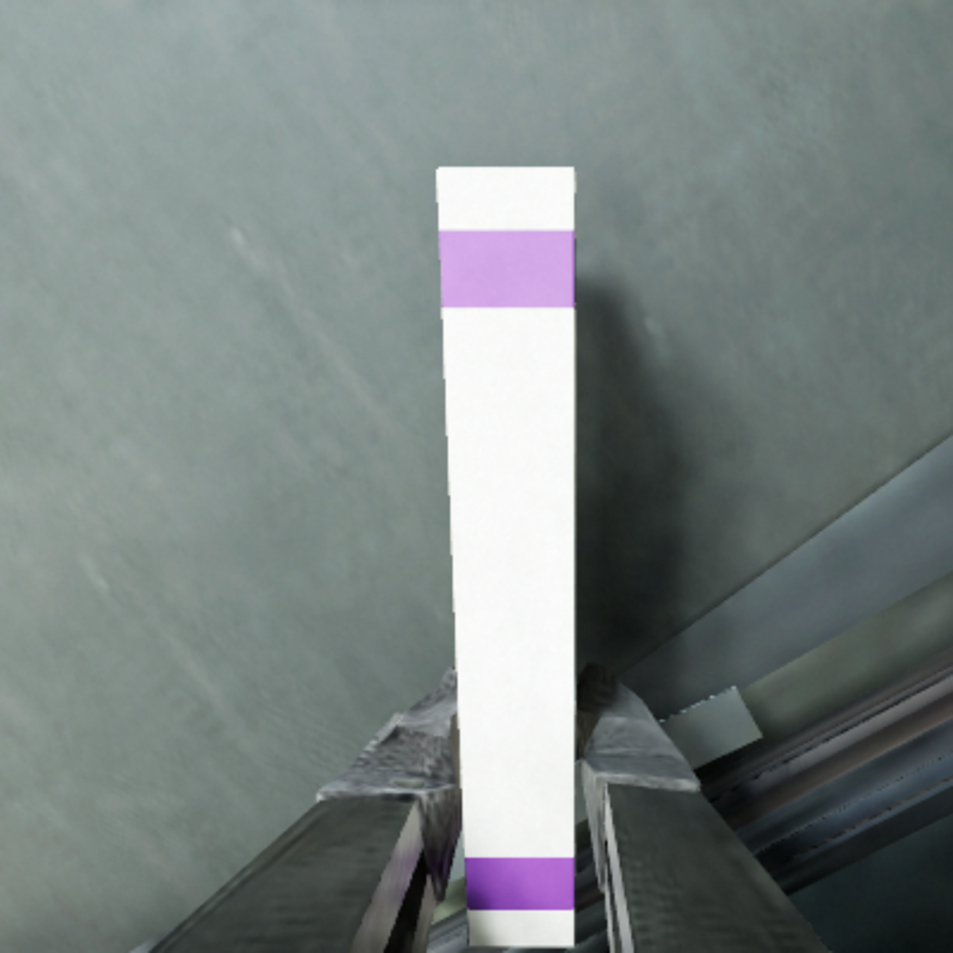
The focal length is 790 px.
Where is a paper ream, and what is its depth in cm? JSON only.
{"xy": [520, 687], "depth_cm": 9.4}
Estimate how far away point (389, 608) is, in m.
0.165
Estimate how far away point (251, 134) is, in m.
0.142
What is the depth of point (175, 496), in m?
0.159
